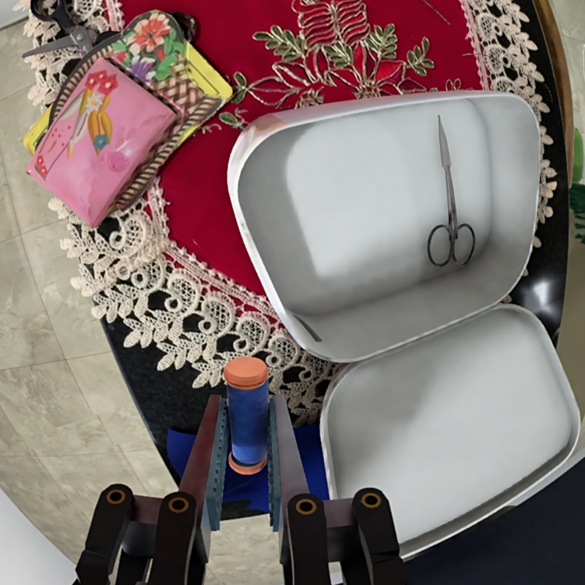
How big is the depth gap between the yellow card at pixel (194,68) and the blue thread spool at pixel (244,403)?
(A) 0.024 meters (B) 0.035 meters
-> (A)
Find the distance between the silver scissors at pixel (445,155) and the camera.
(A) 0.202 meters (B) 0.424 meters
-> (A)
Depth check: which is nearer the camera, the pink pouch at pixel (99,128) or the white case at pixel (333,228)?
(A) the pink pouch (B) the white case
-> (A)
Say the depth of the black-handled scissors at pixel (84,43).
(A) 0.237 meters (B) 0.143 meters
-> (B)
